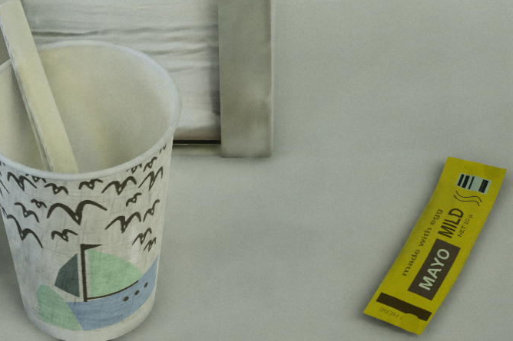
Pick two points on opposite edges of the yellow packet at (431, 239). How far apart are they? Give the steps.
True size ≈ 2.8 cm
Edge pixels: (413, 229), (466, 258)
Size in the image = √((466 − 413)² + (258 − 229)²) = 60 px
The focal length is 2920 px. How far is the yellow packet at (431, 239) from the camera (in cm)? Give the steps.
Distance from the camera = focal length × true size / size in the image = 2920 × 2.8 / 60 = 136.3 cm
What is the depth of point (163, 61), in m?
1.354
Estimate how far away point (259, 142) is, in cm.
137.0
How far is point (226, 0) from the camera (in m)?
1.315
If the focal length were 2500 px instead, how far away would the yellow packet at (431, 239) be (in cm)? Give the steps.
Distance from the camera = focal length × true size / size in the image = 2500 × 2.8 / 60 = 116.7 cm
